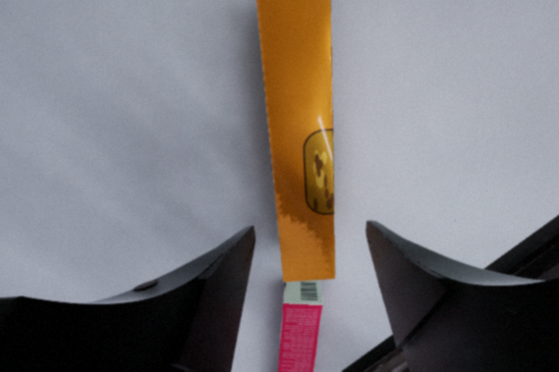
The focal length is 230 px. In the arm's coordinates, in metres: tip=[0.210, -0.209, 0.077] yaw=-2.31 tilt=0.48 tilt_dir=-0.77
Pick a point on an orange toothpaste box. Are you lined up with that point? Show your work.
Orange toothpaste box: pixel (306, 129)
Spot straight below the gripper: (308, 210)
Gap right in the picture ≈ 0.001 m
Gap up in the picture ≈ 0.054 m
Picture right, in the arm's axes = (cos(yaw), sin(yaw)) = (cos(-2.31), sin(-2.31)) = (-0.674, -0.739)
Picture up, in the arm's axes = (-sin(yaw), cos(yaw)) = (0.739, -0.674)
Move = gap right × picture right + gap up × picture up = 0.001 × (-0.674, -0.739) + 0.054 × (0.739, -0.674) = (0.039, -0.037) m
Goal = tip + move = (0.210, -0.209) + (0.039, -0.037) = (0.249, -0.246) m
Length of the move = √(0.039² + (-0.037)²) = 0.054 m
Lined up (within 0.02 m)? 0.054 ≥ 0.02, so no
